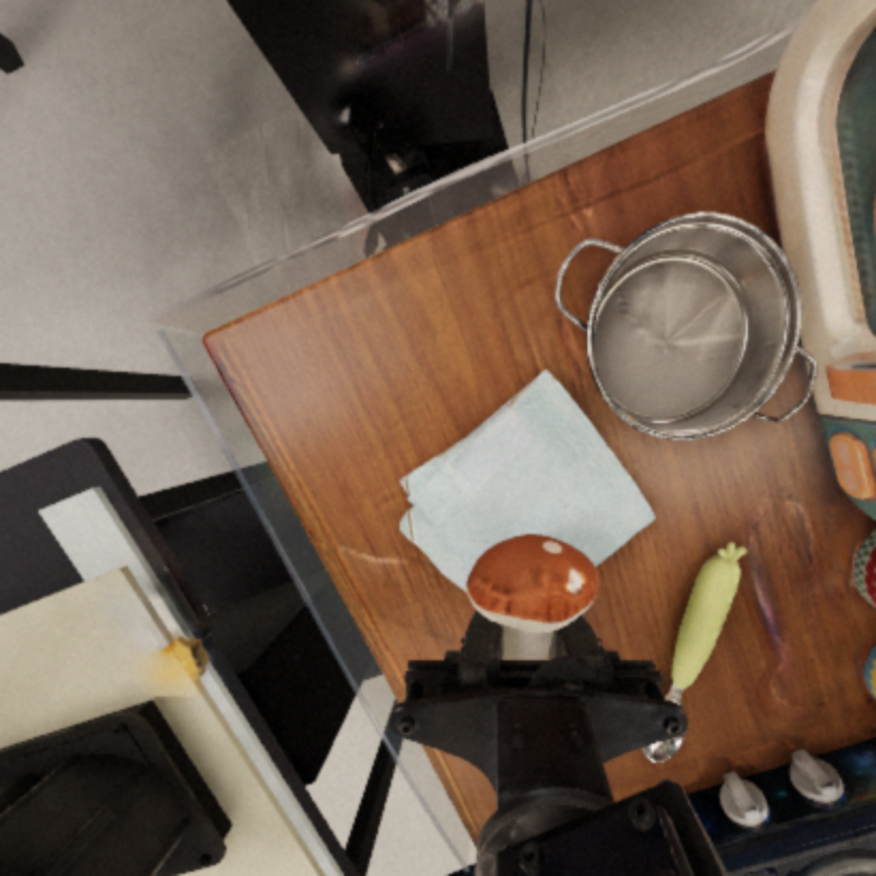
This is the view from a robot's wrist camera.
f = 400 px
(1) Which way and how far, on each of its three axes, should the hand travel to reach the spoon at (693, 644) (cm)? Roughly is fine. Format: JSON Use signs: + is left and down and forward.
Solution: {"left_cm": -11, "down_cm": 4, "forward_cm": 4}
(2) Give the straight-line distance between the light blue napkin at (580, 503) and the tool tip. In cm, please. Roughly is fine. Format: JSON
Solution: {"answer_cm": 7}
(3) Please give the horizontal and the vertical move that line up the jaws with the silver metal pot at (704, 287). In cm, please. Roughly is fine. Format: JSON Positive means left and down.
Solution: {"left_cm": -10, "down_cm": -17}
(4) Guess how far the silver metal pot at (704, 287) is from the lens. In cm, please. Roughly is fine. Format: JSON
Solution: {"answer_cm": 21}
